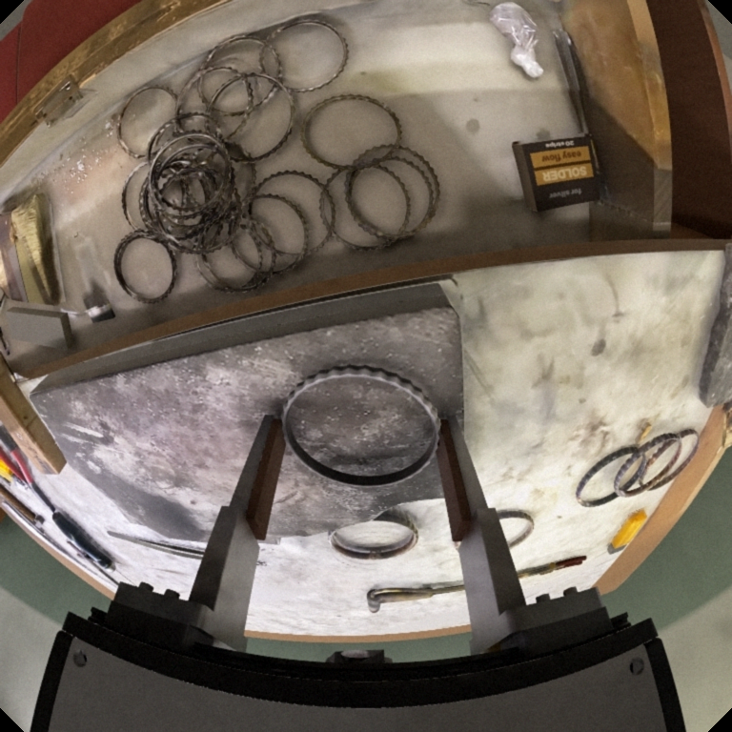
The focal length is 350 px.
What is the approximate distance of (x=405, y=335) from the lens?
0.387 feet

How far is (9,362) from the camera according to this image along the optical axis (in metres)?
0.320

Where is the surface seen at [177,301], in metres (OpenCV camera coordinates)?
(-0.174, -0.060, 0.283)

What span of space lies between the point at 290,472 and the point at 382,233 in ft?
0.578

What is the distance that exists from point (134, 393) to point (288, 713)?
141 millimetres

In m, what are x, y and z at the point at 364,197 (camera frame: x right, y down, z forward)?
(-0.001, -0.127, 0.239)

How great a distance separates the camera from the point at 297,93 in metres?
0.194

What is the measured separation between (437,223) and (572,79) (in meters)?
0.178

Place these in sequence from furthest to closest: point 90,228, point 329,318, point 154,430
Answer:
1. point 90,228
2. point 154,430
3. point 329,318

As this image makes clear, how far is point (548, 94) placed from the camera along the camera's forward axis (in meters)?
0.184

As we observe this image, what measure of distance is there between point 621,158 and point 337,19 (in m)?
0.227

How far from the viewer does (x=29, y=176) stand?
0.641ft

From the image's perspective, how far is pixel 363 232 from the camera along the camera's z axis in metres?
0.254

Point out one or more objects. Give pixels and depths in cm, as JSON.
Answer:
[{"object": "metal blowtorch", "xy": [412, 593], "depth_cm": 28.5}, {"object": "small solder box", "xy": [550, 165], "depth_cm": 20.0}, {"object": "dark grey bangle", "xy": [345, 478], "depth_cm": 14.7}]

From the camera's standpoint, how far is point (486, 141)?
0.211 m

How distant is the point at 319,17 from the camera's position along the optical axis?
158mm

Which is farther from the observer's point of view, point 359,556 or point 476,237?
point 476,237

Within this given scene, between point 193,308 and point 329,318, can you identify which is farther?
point 193,308
